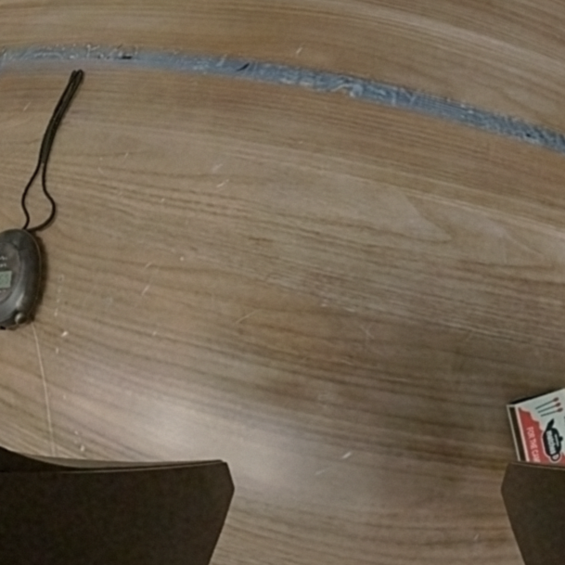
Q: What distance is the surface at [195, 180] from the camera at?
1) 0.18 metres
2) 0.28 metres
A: 2) 0.28 metres
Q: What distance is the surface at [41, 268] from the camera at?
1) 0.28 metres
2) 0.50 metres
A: 1) 0.28 metres
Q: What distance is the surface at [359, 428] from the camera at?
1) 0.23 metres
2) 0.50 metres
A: 1) 0.23 metres
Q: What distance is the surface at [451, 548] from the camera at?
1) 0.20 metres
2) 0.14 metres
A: 1) 0.20 metres
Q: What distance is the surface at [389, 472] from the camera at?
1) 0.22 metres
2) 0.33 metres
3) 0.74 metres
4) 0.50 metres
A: 1) 0.22 metres
